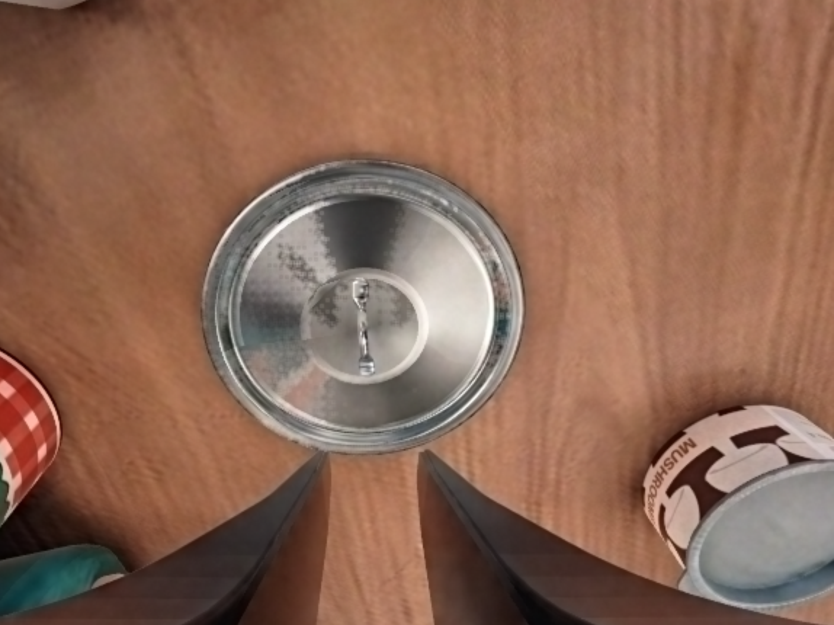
(1) To grasp the silver lid seen at (x=404, y=343), what opening width is needed?
Solution: About 0.099 metres
